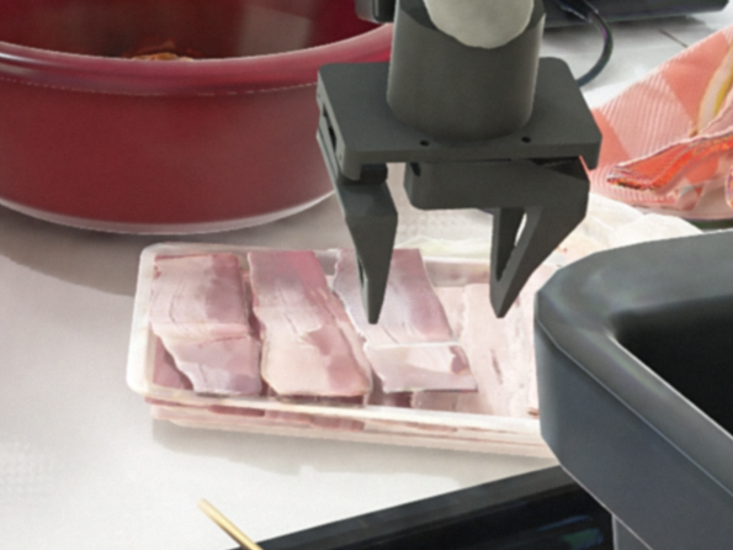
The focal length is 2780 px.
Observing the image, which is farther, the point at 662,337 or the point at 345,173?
the point at 345,173

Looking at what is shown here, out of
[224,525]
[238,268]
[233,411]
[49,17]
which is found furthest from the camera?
[49,17]

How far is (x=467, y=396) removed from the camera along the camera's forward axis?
1.16m

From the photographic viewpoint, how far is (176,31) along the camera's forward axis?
5.024 feet

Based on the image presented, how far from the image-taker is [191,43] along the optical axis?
5.024ft

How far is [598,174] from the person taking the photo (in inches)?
56.75

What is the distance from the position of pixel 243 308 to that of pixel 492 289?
12.1 cm

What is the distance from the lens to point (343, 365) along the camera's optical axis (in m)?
1.16

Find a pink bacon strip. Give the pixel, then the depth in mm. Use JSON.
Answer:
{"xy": [291, 321], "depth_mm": 1199}

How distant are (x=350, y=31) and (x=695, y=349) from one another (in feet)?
2.79

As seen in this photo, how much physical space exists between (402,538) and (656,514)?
0.45 metres

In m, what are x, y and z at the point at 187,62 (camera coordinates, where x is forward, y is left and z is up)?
(1.279, 0.082, 0.098)

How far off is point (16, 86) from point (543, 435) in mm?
700

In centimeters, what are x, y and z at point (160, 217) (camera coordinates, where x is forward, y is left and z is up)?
(133.2, 9.9, 2.7)

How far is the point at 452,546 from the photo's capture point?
1049 millimetres

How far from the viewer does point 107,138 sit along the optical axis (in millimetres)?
1303

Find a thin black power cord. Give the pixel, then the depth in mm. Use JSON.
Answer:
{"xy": [578, 4], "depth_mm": 1634}

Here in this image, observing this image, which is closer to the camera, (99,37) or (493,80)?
(493,80)

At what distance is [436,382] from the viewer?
1.15 meters
